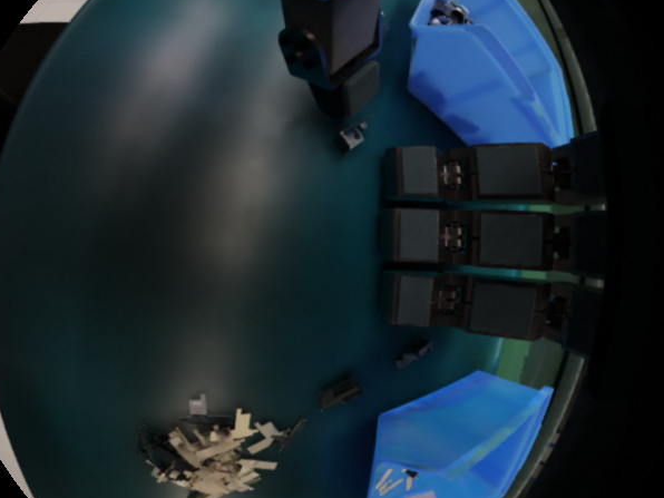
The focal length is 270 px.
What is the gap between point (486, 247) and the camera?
10.5 centimetres

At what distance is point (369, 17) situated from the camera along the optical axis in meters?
0.066

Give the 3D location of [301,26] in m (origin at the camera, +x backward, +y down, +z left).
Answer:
(-0.062, -0.068, 0.009)

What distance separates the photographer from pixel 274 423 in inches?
4.34

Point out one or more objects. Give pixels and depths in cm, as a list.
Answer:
- blue bin (469,421): 11.5 cm
- dark grey component (343,142): 11.1 cm
- grey housing (340,390): 11.8 cm

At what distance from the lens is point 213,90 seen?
9.3 cm

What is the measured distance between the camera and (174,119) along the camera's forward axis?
87 mm

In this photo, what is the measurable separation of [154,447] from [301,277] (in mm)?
106

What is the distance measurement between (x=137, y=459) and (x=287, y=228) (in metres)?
0.141

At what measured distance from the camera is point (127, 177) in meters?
0.080

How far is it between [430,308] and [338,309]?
4.3 cm

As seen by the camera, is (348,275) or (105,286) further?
(348,275)

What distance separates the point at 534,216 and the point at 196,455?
0.181 metres

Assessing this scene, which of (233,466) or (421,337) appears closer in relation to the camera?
(233,466)

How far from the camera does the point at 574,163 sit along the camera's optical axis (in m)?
0.075

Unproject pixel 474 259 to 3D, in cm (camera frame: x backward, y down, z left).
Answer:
(-11.2, 0.4, -6.6)

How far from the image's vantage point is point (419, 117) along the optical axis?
0.466 feet

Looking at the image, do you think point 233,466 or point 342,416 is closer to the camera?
point 233,466
